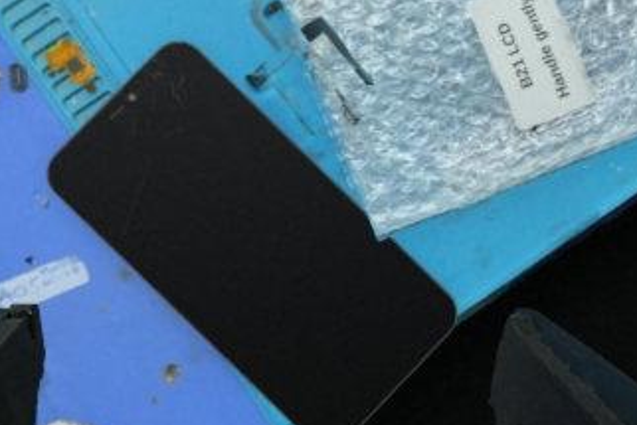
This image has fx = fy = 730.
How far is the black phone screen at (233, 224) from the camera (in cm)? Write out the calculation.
Physical span ≈ 14.4 cm
Opposite edges: (107, 101), (399, 387)
Apparent span = √((399 - 107)² + (387 - 101)²) = 409 px
Depth = focal length × physical span / apparent span = 730 × 14.4 / 409 = 25.7 cm
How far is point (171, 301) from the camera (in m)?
0.257
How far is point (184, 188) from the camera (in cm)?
25.8
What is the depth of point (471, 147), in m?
0.259
